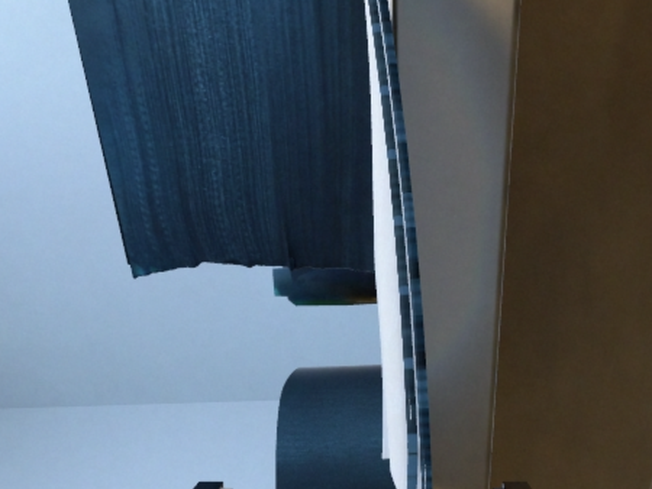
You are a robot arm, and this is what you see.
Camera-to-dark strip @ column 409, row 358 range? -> 11.1 centimeters
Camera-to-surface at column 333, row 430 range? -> 58.6 centimeters
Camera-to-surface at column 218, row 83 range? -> 48.3 centimeters
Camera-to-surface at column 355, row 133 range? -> 49.3 centimeters
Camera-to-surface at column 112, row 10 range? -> 46.5 centimeters
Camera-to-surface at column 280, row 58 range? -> 47.3 centimeters
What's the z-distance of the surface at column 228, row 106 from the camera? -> 49.1 centimeters
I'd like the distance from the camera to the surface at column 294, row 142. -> 49.9 centimeters
